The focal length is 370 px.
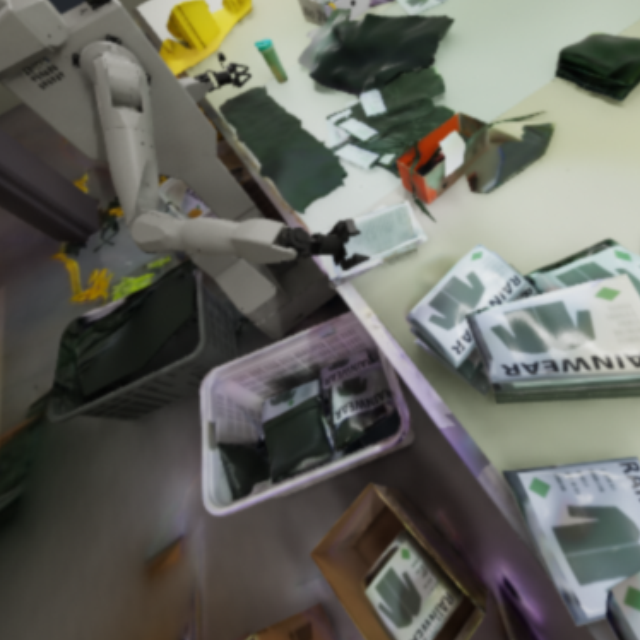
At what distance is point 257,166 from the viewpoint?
1668 mm

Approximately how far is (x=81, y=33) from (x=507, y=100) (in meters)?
1.360

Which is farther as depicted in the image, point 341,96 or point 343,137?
point 341,96

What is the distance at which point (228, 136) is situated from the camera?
1.884m

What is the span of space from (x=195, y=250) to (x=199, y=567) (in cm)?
149.6

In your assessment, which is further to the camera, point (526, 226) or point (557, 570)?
point (526, 226)

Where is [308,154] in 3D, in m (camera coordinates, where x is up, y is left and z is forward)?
(0.703, 0.024, 1.550)

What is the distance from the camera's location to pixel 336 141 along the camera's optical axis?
1.523 m

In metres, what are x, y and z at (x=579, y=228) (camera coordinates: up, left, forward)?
(0.271, -0.751, 0.914)

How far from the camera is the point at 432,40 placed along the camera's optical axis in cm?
151.0

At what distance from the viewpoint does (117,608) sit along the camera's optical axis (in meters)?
1.976

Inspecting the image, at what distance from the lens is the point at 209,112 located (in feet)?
6.817

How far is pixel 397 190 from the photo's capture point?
127.1 cm

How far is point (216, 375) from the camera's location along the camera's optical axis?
1803 millimetres

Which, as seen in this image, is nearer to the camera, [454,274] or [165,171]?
[454,274]

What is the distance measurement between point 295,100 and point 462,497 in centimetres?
197.2

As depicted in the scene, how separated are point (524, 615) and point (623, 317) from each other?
123.6 cm
